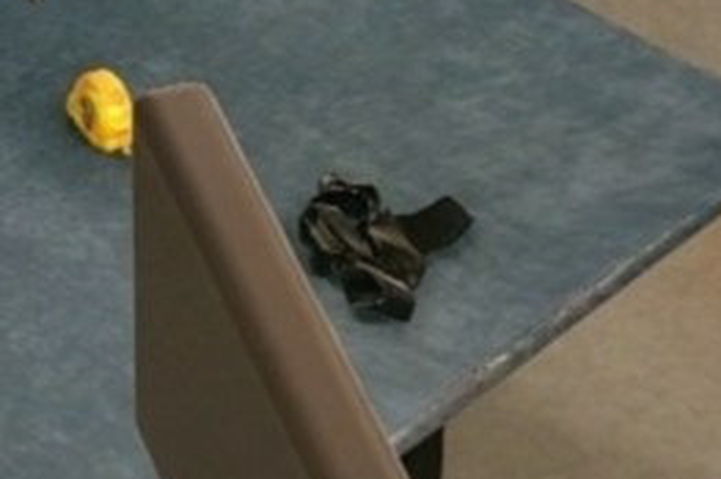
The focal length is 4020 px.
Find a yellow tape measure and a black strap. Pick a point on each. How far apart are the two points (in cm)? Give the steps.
Yellow tape measure: at (97, 103), depth ≈ 373.6 cm
Black strap: at (356, 246), depth ≈ 362.4 cm
Difference in the image plane ≈ 27.4 cm
Depth difference = 373.6 - 362.4 = 11.2 cm
Straight-line distance = √(difference in the image plane² + depth difference²) = √(27.4² + 11.2²) = 29.6 cm
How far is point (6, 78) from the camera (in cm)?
384.9
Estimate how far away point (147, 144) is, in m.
1.880
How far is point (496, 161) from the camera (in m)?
3.774
